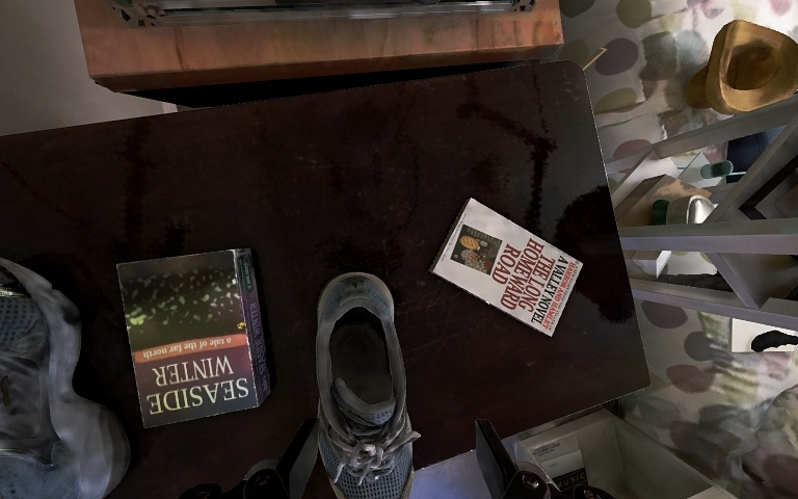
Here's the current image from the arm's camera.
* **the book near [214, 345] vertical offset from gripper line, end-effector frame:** Up by 1.5 centimeters
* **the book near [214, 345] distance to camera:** 25.8 centimeters
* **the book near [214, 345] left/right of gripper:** Left
